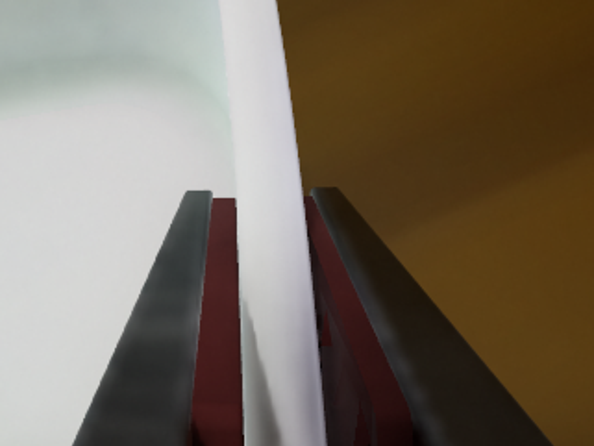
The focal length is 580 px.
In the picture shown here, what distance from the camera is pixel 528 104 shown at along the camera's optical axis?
0.17 m

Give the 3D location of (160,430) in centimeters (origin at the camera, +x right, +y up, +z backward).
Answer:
(-0.8, -1.1, -3.1)

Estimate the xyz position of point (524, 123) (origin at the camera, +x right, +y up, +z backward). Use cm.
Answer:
(5.6, 2.7, -16.6)

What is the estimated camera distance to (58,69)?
0.13 meters

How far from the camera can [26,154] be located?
0.428ft

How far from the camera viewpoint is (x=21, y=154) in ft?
0.43

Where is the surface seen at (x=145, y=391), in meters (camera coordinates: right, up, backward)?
(-0.009, -0.010, -0.034)

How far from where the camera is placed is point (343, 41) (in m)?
0.18

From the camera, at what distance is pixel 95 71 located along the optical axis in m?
0.13

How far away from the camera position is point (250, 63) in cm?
6.0

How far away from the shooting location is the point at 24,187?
0.417 feet

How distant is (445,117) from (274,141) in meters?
0.12

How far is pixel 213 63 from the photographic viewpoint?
0.345 ft
